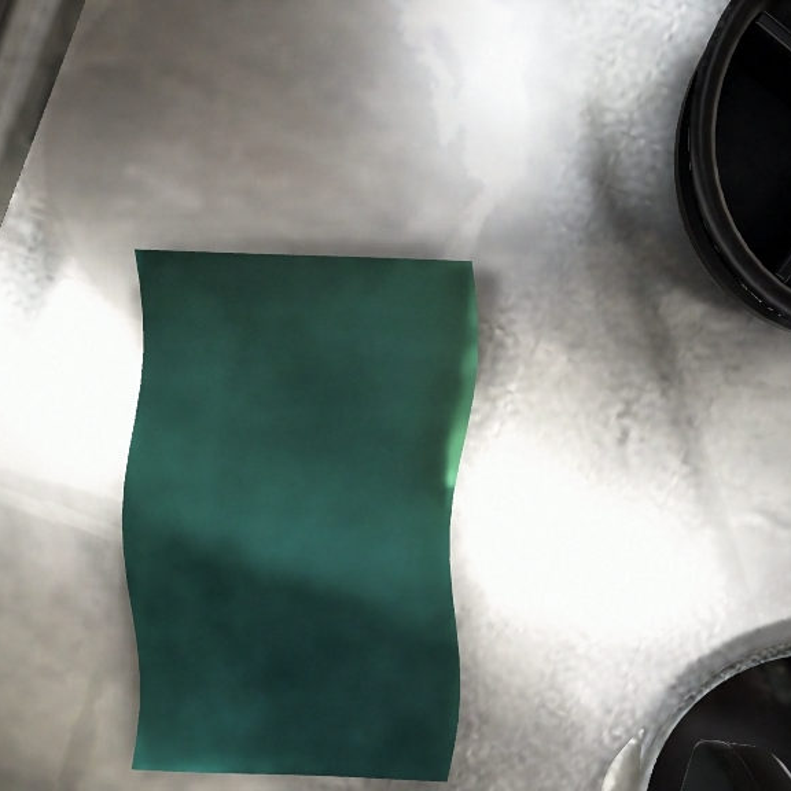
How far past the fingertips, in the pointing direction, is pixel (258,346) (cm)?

5.8cm or so.

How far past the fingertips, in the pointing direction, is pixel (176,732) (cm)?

3.5cm or so.

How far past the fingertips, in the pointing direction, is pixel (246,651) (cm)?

4.0cm or so.

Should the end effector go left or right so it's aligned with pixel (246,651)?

For pixel (246,651), it's left.

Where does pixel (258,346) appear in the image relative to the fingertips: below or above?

In the image, pixel (258,346) is above the fingertips.

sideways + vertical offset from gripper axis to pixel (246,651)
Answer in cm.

Move 1.6cm to the left and 2.8cm down.

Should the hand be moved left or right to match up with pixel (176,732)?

I'm going with left.

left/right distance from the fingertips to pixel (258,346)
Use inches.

Estimate: 0.5in to the left.

